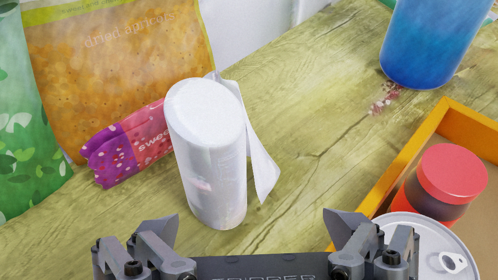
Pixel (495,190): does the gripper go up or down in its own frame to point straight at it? Down
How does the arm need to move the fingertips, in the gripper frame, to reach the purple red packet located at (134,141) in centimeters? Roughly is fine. Left: 11 cm; up: 2 cm; forward: 19 cm
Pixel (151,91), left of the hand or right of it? Left
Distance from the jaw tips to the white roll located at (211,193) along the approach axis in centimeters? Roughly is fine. 13 cm
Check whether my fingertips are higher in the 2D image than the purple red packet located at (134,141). No
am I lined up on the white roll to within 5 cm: Yes
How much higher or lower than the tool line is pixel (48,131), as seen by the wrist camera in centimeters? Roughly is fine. Up: 3 cm
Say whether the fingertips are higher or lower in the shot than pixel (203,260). Higher
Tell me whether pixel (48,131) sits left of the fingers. Yes
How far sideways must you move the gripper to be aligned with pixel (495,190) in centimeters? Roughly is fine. Right: 29 cm
